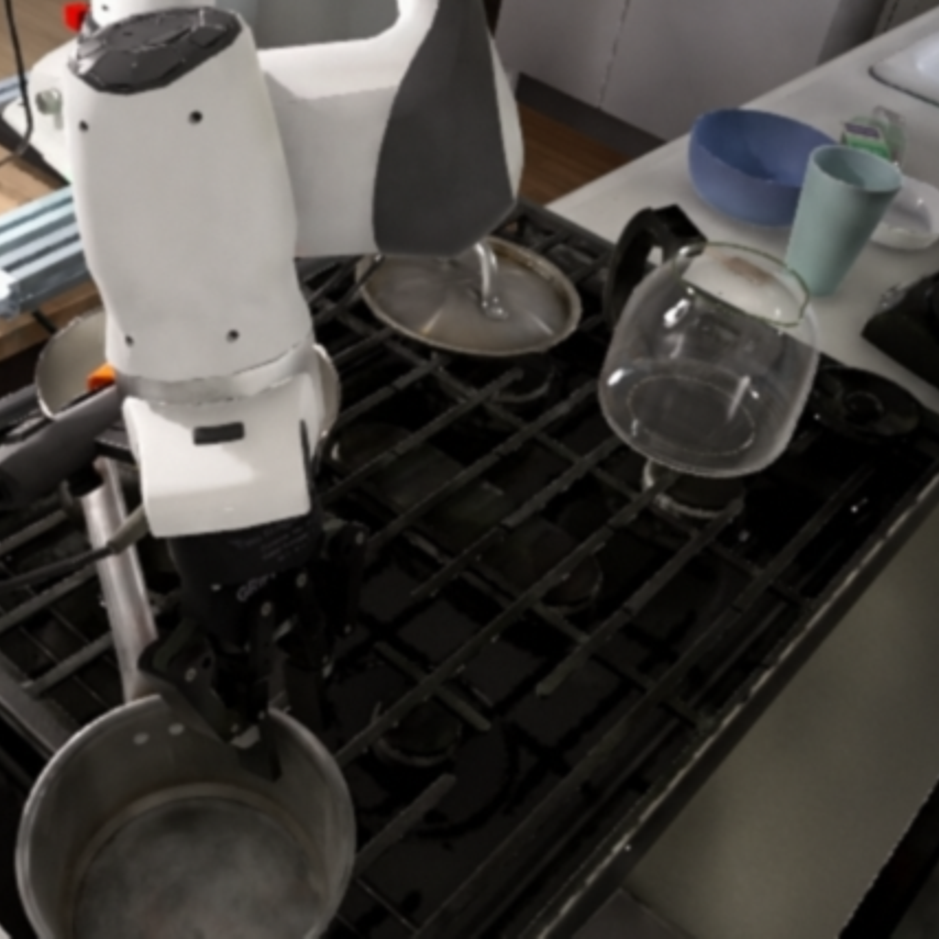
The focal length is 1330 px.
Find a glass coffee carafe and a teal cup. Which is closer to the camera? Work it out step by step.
Glass coffee carafe: at (706, 379), depth ≈ 93.7 cm
Teal cup: at (827, 223), depth ≈ 124.2 cm
Compare the depths: 93.7 < 124.2
Closer to the camera: glass coffee carafe
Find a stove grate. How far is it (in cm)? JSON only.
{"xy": [561, 794], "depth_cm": 75.6}
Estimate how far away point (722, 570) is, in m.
1.015
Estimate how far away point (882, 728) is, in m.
0.500
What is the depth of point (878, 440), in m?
1.051
